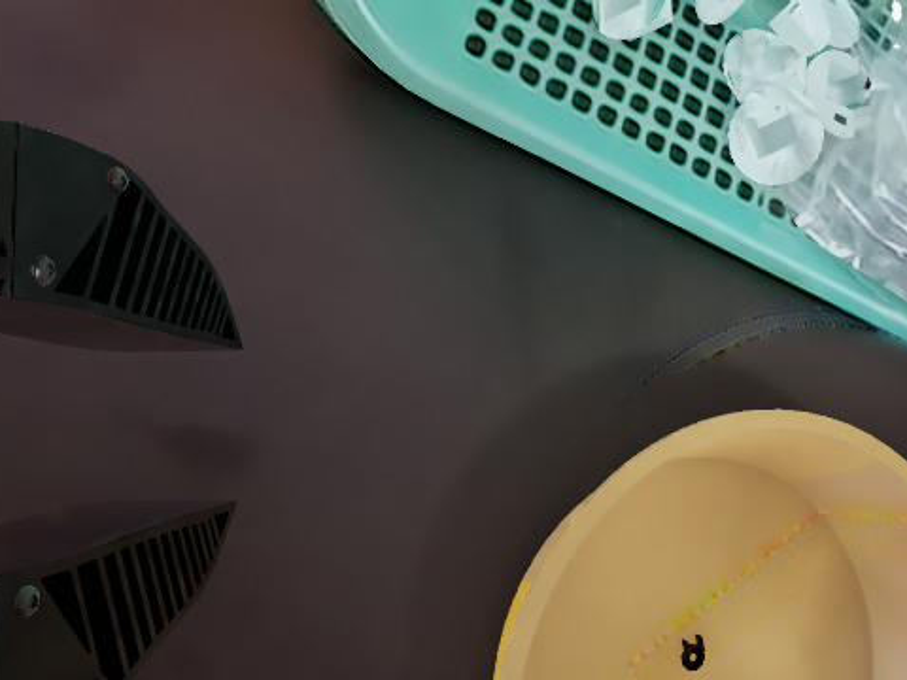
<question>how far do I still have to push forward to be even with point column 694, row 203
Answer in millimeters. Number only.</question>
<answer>184</answer>
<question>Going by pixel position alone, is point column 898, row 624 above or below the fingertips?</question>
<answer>Below</answer>
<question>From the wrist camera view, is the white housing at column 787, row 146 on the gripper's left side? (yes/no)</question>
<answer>No</answer>
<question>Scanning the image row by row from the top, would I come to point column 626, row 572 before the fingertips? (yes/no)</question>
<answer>No</answer>
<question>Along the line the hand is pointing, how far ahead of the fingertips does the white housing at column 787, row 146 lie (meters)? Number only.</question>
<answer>0.200</answer>
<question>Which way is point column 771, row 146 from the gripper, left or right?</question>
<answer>right</answer>
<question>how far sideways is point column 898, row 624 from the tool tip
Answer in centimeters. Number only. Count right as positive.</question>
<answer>18.0</answer>
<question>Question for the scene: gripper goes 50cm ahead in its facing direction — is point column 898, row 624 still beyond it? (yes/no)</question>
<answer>No</answer>
